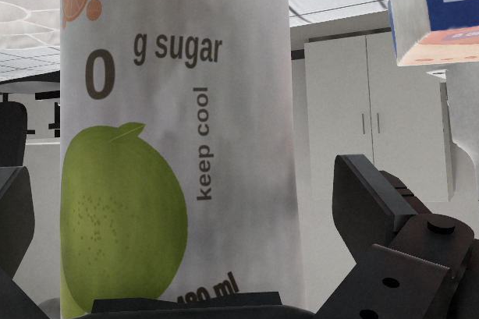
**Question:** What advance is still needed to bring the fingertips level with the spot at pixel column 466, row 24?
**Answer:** 2.0 inches

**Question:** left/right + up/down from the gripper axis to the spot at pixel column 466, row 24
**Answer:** 4.2 inches right / 1.5 inches up

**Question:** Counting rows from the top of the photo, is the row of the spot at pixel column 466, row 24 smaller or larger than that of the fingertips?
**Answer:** smaller

